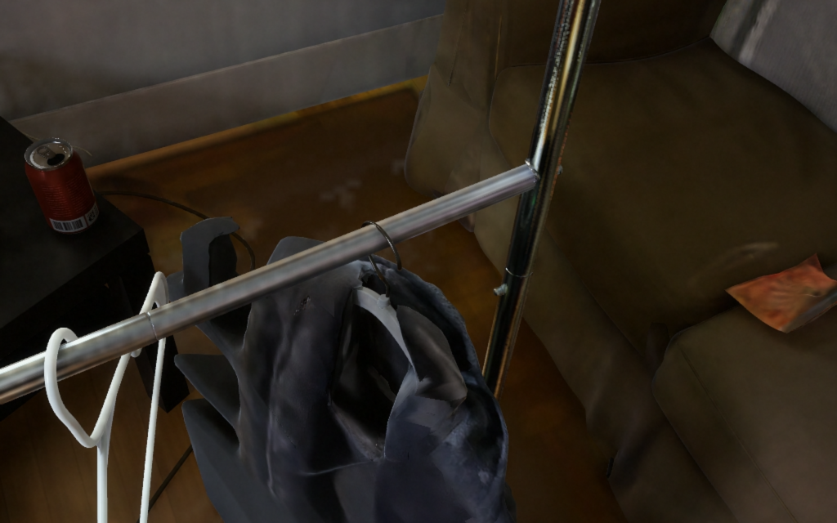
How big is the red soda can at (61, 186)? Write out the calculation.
True span ≈ 12.8 cm
Edge pixels: (42, 139), (81, 232)
Apparent span = √((81 − 42)² + (232 − 139)²) = 101 px
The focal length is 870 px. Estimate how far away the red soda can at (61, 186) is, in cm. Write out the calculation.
Distance from the camera = focal length × true span / apparent span = 870 × 12.8 / 101 = 110.3 cm
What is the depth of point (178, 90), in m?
1.753
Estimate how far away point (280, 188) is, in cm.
178.6
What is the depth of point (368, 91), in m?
1.988
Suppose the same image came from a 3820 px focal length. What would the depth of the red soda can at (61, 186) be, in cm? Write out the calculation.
Distance from the camera = focal length × true span / apparent span = 3820 × 12.8 / 101 = 484.1 cm
